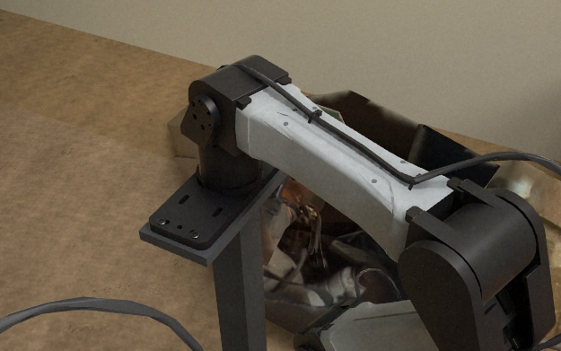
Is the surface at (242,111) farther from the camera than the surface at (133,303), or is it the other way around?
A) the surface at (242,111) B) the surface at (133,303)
A) the surface at (242,111)
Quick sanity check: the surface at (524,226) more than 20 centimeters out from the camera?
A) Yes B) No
A) Yes
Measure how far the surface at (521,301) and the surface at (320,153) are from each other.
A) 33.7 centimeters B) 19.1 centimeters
B) 19.1 centimeters
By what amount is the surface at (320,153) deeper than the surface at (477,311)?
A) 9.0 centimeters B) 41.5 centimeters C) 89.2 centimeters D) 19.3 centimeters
A) 9.0 centimeters
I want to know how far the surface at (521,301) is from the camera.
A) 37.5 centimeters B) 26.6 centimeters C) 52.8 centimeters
C) 52.8 centimeters
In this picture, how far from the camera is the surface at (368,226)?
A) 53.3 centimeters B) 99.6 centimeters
A) 53.3 centimeters
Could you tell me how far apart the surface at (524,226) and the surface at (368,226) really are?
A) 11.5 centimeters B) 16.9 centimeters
A) 11.5 centimeters
